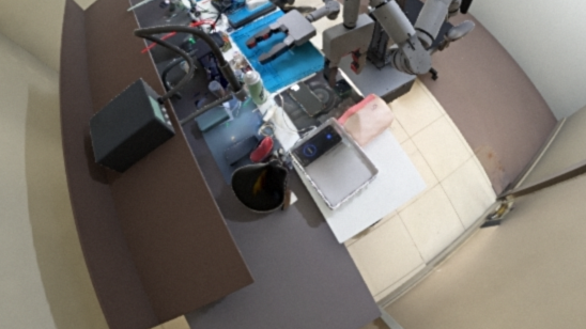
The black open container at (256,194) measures 7.7 inches across.
